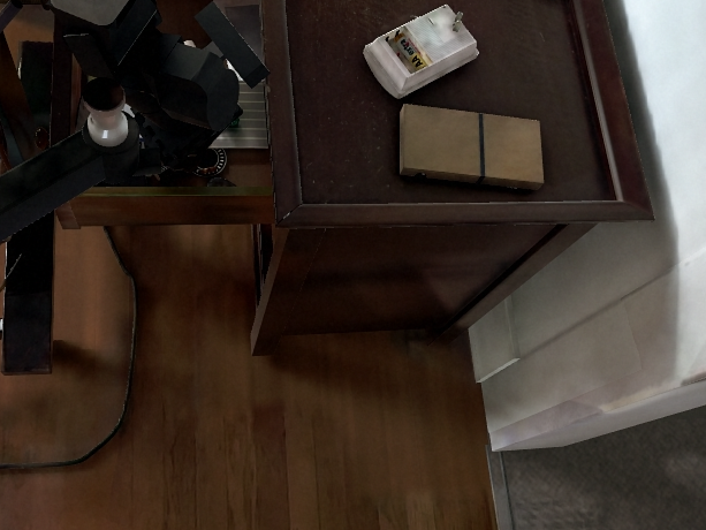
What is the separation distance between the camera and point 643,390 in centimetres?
97.0

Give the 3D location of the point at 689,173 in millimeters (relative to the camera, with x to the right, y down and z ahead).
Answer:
(374, -102, 872)

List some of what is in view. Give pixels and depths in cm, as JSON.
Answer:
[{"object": "white box", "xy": [443, 38], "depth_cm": 89.4}, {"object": "brown notebook", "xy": [490, 146], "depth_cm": 87.8}]

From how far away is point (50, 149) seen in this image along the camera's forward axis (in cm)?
32.8

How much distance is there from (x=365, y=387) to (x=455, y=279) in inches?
16.08

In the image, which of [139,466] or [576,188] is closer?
[576,188]

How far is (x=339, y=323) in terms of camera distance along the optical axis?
131.1 centimetres

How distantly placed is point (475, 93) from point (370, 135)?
144 mm

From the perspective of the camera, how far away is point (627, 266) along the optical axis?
3.282 ft

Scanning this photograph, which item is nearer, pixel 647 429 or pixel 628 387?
pixel 628 387

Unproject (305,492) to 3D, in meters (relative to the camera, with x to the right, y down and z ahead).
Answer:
(-0.083, 0.400, 1.384)

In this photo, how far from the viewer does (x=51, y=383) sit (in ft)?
4.479

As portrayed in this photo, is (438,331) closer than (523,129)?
No

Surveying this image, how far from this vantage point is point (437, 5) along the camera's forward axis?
37.74 inches

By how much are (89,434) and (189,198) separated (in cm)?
66.3

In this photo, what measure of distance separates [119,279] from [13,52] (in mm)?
523

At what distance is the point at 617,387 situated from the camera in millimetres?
1028

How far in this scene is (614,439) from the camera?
1.520 metres
